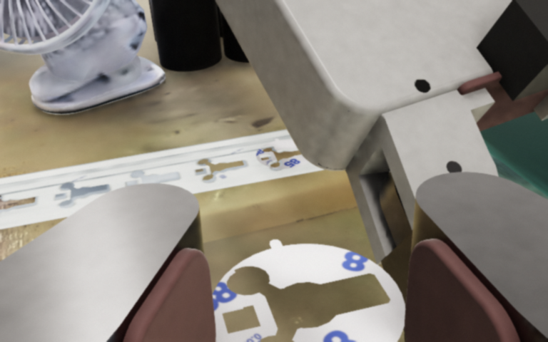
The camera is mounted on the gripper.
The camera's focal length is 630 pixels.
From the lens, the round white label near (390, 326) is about 13 cm away.
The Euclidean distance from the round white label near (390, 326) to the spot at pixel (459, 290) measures 3 cm.
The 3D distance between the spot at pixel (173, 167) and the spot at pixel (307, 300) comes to 16 cm.
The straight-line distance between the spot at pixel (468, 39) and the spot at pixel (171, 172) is 26 cm.
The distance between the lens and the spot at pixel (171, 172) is 43 cm.
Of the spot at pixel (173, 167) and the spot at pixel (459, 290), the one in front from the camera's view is the spot at pixel (459, 290).
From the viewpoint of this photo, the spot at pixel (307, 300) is 32 cm away.
